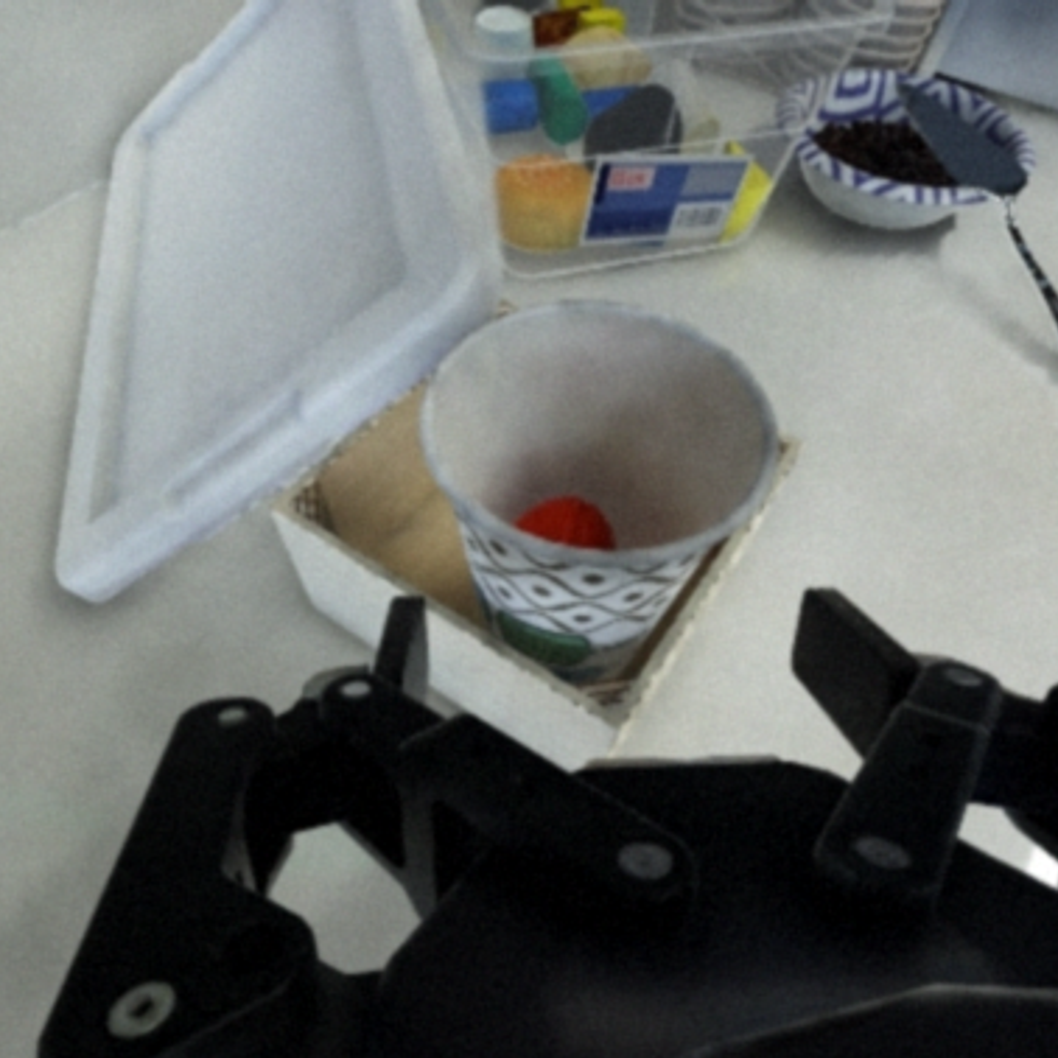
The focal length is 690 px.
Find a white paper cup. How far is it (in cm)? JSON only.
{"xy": [653, 471], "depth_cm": 22.6}
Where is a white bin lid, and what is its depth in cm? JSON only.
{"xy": [292, 309], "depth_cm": 24.4}
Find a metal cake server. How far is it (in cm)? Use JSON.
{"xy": [995, 166], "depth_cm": 38.3}
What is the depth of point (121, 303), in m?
0.327
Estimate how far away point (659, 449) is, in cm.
21.8
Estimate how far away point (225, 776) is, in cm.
9.2
